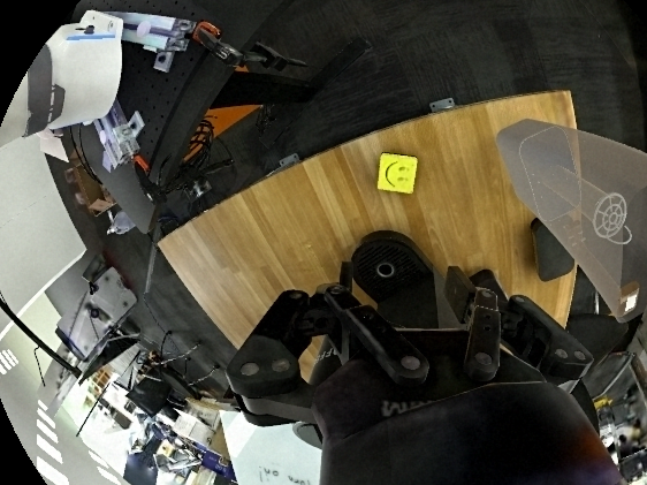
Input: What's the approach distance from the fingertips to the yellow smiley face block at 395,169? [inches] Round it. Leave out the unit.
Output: 8
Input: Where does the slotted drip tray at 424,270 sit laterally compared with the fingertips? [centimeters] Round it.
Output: right by 8
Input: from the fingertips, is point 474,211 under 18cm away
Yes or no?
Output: no
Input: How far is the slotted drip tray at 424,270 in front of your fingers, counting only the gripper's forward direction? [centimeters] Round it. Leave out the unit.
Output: 22
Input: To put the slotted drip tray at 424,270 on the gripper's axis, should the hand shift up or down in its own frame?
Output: down
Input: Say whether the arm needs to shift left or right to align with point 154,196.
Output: left
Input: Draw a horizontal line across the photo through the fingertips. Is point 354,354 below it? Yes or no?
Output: yes
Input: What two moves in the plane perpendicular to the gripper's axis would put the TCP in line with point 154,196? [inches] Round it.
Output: left by 14 and up by 2
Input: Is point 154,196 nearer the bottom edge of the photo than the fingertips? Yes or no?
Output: no
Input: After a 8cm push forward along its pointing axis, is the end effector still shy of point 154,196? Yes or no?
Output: yes
